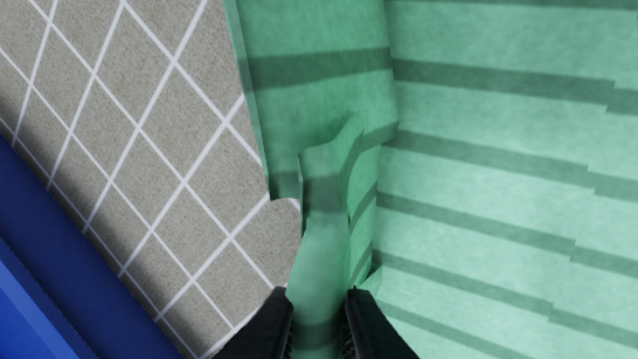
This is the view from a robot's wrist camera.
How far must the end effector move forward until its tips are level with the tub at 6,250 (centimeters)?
13.2
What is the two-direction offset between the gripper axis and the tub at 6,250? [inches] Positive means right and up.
-7.1, -2.0
